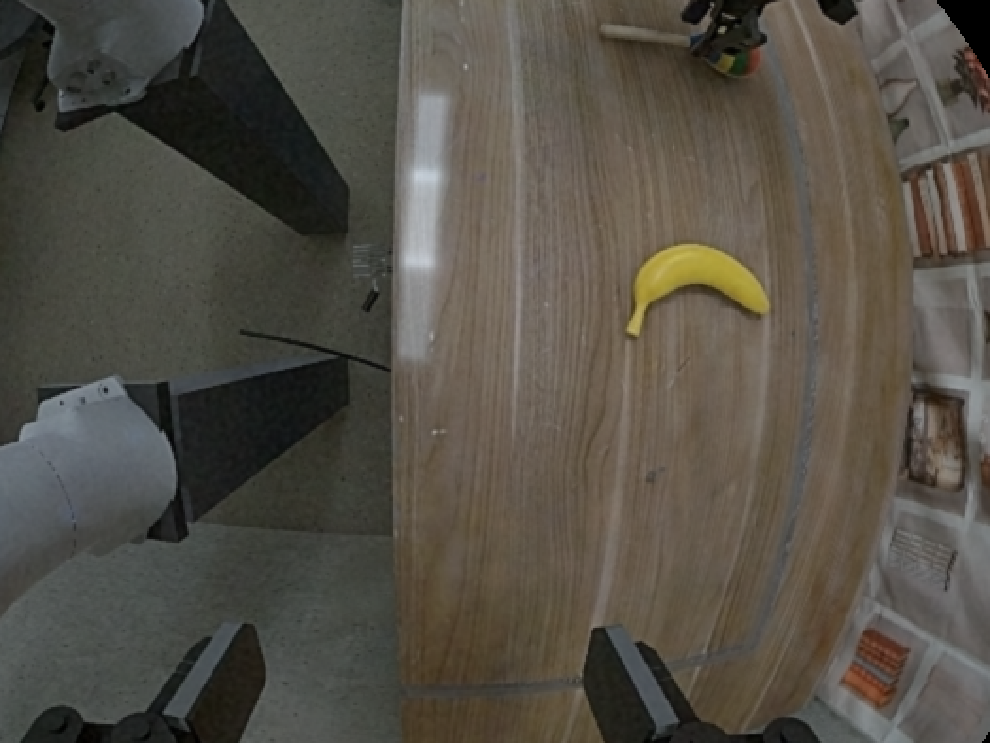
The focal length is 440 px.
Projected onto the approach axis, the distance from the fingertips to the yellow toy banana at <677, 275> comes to 10 inches.
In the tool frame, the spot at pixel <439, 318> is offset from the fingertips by 0 inches to the right, 4 inches up and 12 inches forward.
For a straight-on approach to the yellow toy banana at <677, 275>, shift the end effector 9 inches to the right and 5 inches up.
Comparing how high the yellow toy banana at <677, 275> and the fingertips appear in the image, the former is higher.
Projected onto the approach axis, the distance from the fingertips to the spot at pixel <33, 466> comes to 5 inches.
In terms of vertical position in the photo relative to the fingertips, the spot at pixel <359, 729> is further down.
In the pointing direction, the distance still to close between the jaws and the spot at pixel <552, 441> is 12 inches.
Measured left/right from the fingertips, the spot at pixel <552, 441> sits 4 inches to the right.
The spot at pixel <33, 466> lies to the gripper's left.
